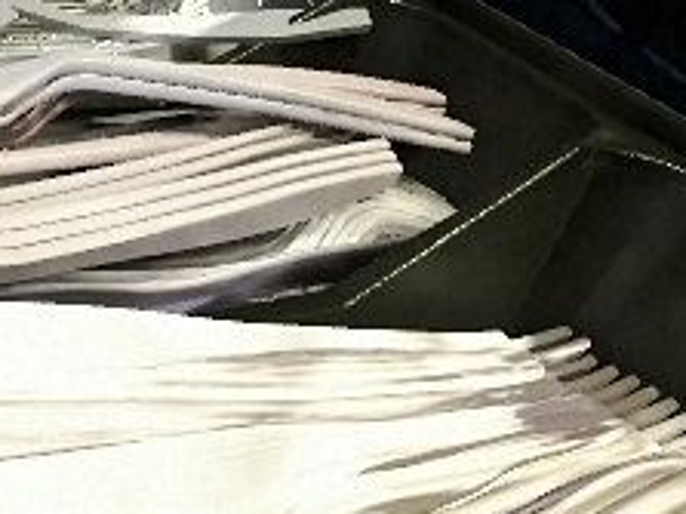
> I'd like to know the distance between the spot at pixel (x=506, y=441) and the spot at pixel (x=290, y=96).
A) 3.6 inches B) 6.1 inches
A
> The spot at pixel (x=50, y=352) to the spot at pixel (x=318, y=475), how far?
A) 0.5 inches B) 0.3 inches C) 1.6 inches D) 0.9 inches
C
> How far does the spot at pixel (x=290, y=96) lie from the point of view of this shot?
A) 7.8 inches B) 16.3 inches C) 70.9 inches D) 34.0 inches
A
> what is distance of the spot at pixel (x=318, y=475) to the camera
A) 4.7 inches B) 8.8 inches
A
